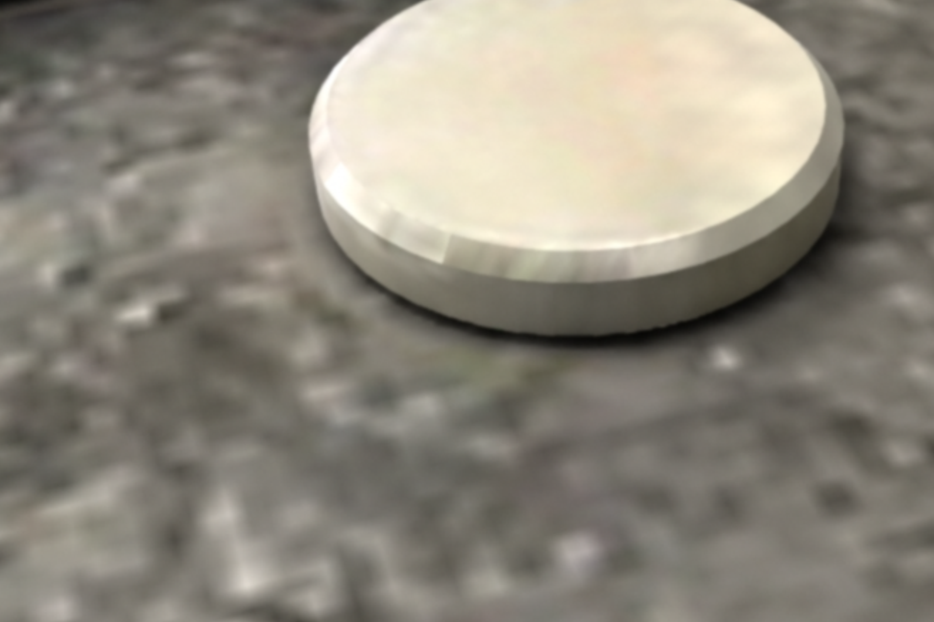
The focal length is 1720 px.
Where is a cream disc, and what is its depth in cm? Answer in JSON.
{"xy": [492, 178], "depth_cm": 16.0}
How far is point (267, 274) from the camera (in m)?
0.165
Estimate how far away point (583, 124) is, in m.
0.166
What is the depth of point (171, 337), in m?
0.159
